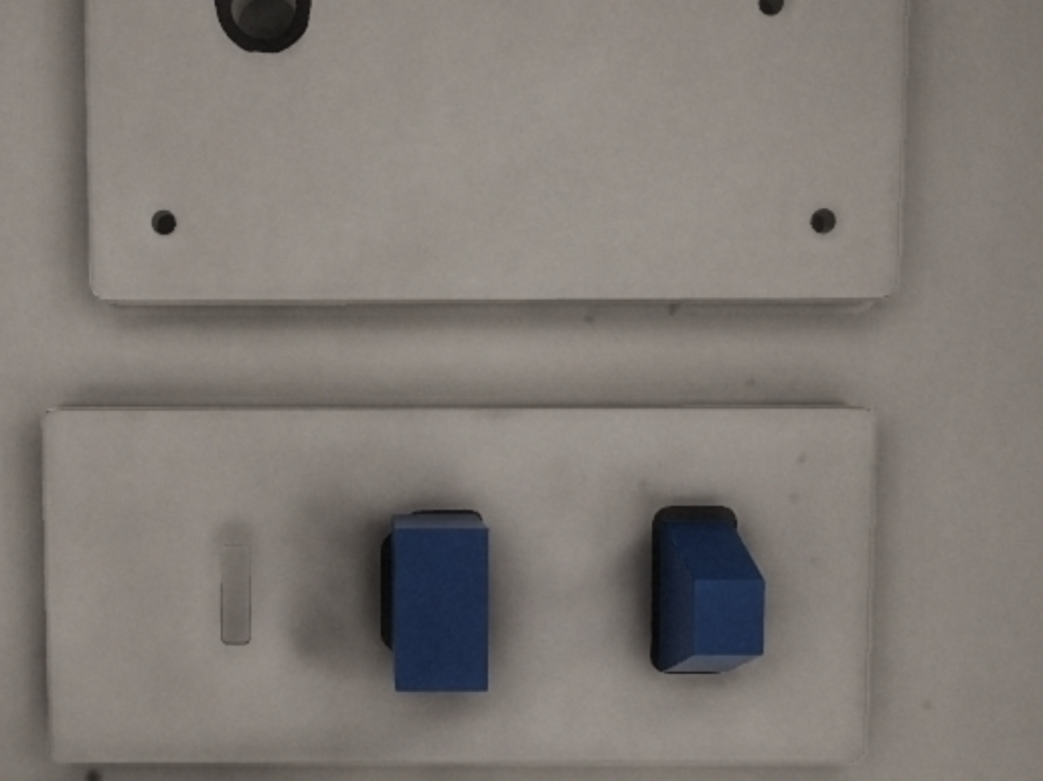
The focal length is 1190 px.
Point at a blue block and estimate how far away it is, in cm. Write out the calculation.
Location: (695, 589)
Endpoints: (711, 671), (713, 520)
Apparent span = sqrt((713 - 711)^2 + (671 - 520)^2) = 151 px
Actual span: about 2.1 cm
Distance from the camera = focal length * actual span / apparent span = 1190 * 2.1 / 151 = 16.5 cm
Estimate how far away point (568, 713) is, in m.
0.169
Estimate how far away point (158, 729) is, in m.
0.169
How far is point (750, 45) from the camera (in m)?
0.161
